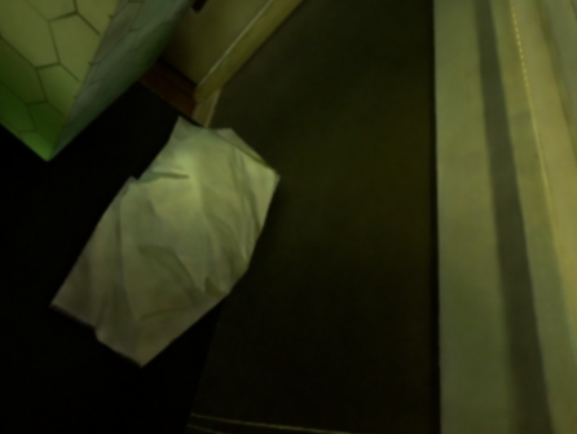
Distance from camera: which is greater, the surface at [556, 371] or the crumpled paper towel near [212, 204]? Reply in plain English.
Farther: the crumpled paper towel near [212, 204]

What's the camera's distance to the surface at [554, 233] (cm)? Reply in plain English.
About 22.1 cm.

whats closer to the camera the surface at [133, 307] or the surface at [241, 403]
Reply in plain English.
The closer one is the surface at [133, 307].

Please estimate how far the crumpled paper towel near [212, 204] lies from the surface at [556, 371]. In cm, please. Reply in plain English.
About 21.8 cm, straight-line.

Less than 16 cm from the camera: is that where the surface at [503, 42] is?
nope

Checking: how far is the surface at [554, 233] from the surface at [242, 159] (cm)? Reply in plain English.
Approximately 22.1 cm.

